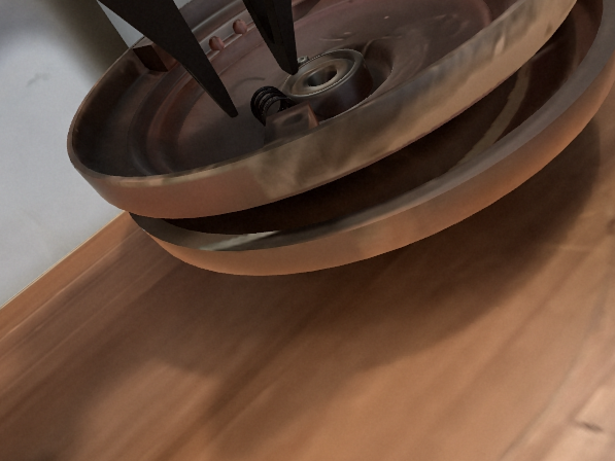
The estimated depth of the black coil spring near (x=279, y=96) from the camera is 20.9 cm.
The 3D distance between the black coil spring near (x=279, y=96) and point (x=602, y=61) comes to 12.0 cm.
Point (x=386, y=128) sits 13.1 cm from the camera.
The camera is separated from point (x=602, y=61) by 14.3 cm.
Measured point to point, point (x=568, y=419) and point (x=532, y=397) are 1.0 cm apart.
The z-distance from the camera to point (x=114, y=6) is 15.0 cm.
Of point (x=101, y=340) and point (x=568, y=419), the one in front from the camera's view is point (x=568, y=419).
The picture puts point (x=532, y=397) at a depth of 13.7 cm.
